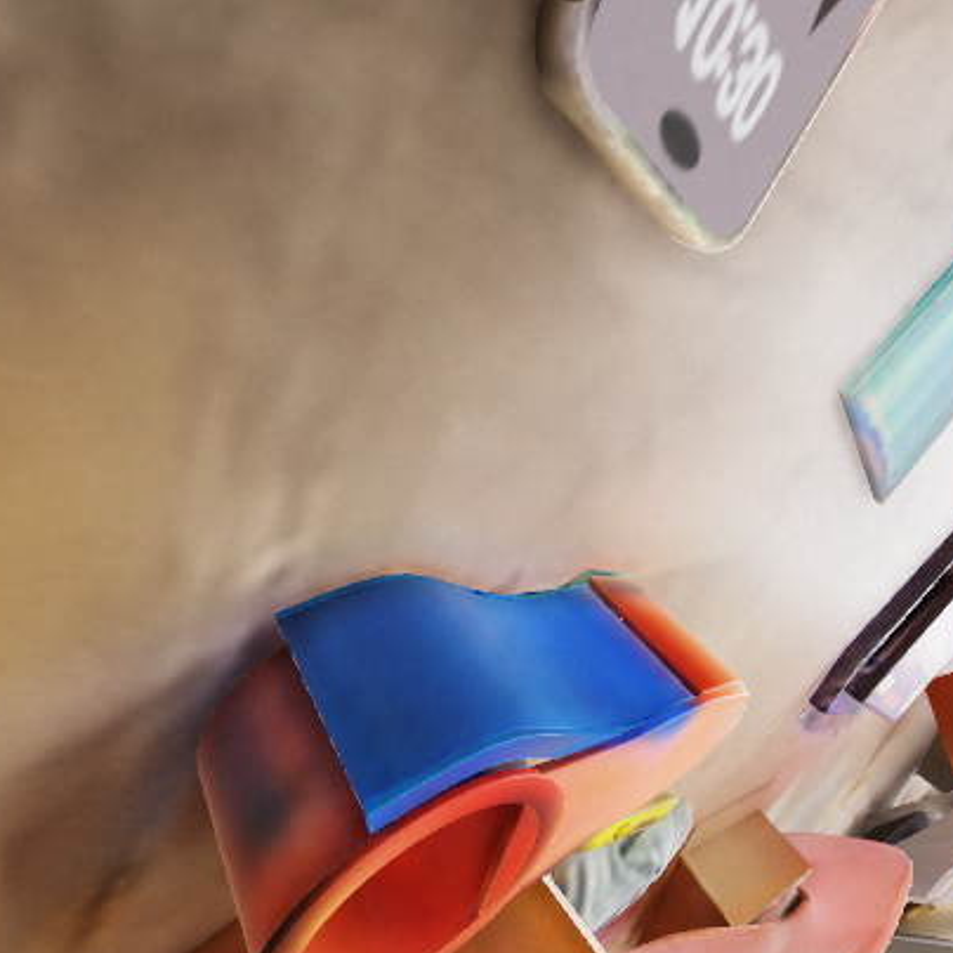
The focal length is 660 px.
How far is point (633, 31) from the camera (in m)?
0.130
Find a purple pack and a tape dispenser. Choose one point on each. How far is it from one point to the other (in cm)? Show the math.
Purple pack: pixel (885, 694), depth ≈ 55.3 cm
Tape dispenser: pixel (359, 789), depth ≈ 13.3 cm
Difference across the image ≈ 35.5 cm
Depth difference = 55.3 − 13.3 = 42.0 cm
Distance = √(difference across the image² + depth difference²) = √(35.5² + 42.0²) = 55.0 cm
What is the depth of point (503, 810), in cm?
19.1
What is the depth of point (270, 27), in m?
0.107
